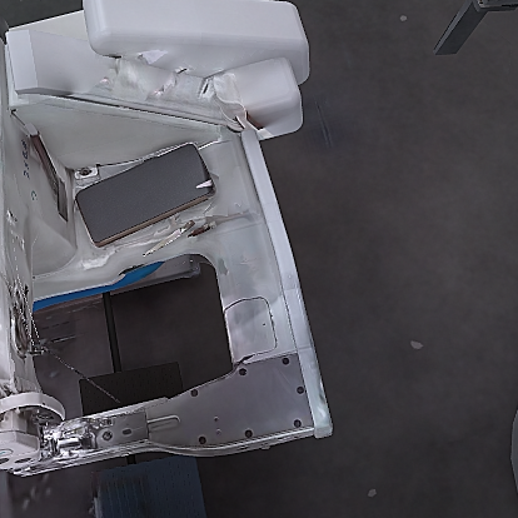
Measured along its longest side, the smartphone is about 165 mm.
